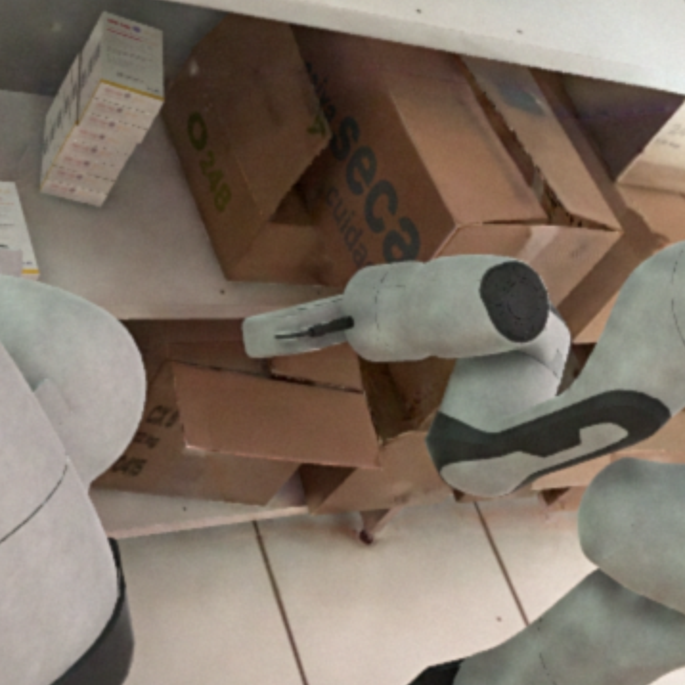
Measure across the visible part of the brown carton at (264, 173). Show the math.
Real size ≈ 34.3 cm
Opposite edges: (210, 30), (307, 285)
Size in the image = sqrt((307 - 210)^2 + (285 - 30)^2) = 273 px
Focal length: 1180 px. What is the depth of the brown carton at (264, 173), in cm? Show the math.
Depth = focal length * real size / size in the image = 1180 * 34.3 / 273 = 148.3 cm
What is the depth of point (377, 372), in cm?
210.6
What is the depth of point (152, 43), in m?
1.356
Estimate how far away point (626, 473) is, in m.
0.995
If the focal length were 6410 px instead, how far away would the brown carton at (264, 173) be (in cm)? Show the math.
Depth = focal length * real size / size in the image = 6410 * 34.3 / 273 = 805.4 cm
